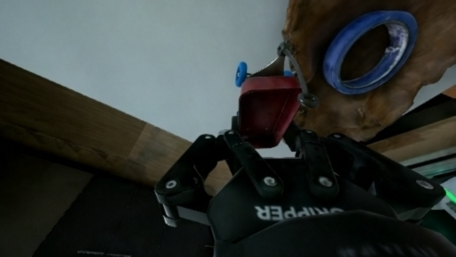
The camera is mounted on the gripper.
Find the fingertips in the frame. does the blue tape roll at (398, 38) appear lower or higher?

higher

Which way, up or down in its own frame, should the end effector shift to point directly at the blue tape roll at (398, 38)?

up

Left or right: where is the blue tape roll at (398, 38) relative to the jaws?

right

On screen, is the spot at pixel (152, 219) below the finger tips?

yes

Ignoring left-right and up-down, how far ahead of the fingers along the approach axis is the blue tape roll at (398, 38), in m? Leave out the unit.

0.069

